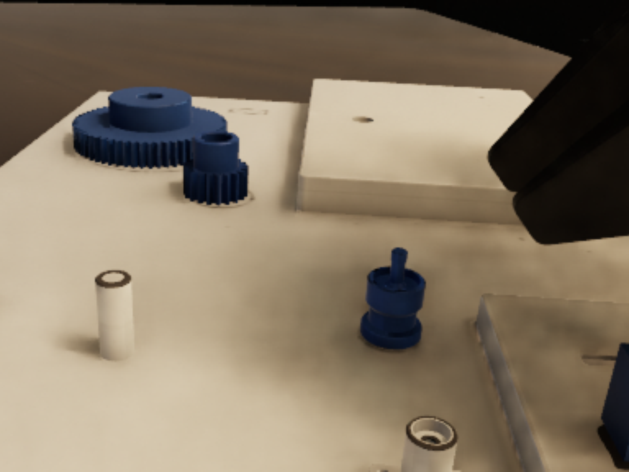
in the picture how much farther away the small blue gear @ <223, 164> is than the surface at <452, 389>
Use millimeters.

approx. 87 millimeters

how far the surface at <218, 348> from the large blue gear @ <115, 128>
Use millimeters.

approx. 150 millimeters

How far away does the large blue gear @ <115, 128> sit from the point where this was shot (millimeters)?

approx. 293 millimeters

